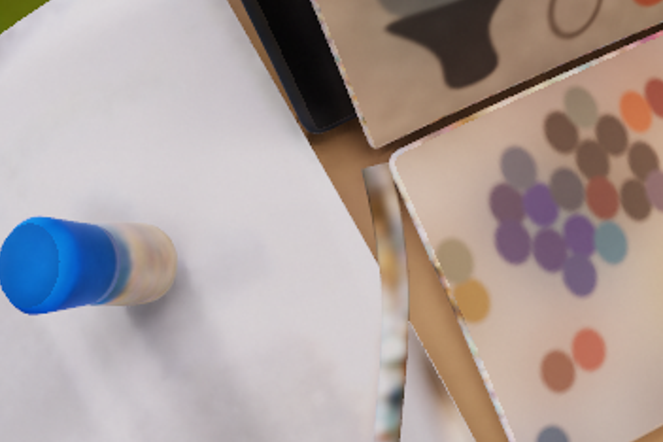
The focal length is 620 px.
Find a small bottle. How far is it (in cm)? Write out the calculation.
Location: (157, 271)
Endpoints: (133, 221), (133, 305)
Span in the image = 305 - 221 = 84 px
Physical span ≈ 2.6 cm
Distance = focal length × physical span / span in the image = 620 × 2.6 / 84 = 19.2 cm
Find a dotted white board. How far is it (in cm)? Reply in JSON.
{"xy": [571, 282], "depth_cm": 20.2}
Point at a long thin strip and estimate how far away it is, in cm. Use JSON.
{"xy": [390, 240], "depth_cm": 20.5}
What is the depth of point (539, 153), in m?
0.20
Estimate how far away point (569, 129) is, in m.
0.20
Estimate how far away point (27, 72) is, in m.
0.21
